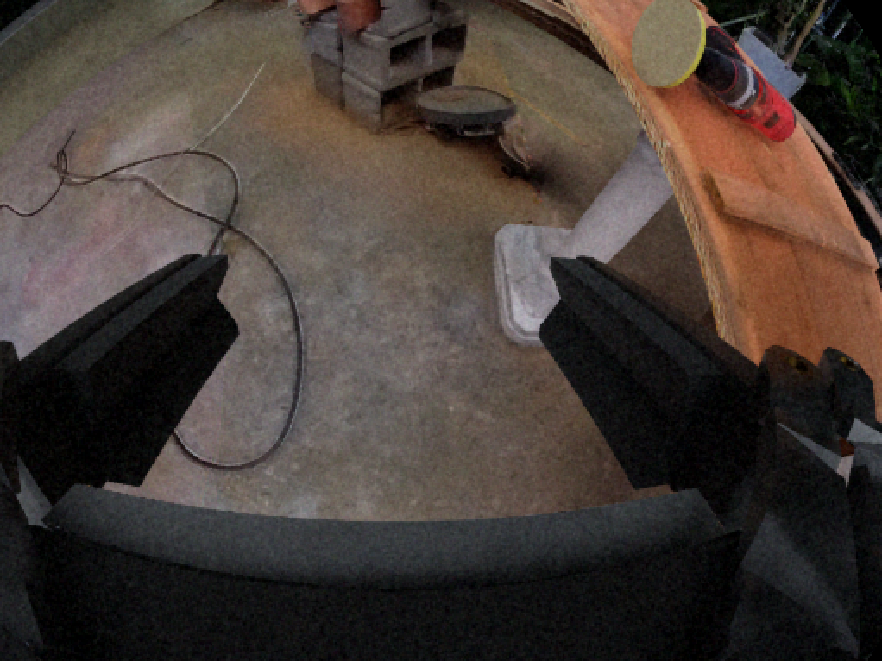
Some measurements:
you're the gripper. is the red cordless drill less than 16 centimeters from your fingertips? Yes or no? No.
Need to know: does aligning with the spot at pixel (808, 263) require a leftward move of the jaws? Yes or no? No.
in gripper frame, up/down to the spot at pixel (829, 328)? Down: 3.6 centimeters.
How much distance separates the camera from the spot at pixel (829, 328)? ~17.3 centimeters.
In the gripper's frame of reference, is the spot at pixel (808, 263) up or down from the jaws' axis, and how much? Up: 0.5 centimeters.
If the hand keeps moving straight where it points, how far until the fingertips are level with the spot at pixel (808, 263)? ~10.0 centimeters.
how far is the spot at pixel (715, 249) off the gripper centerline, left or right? Right: 21.0 centimeters.
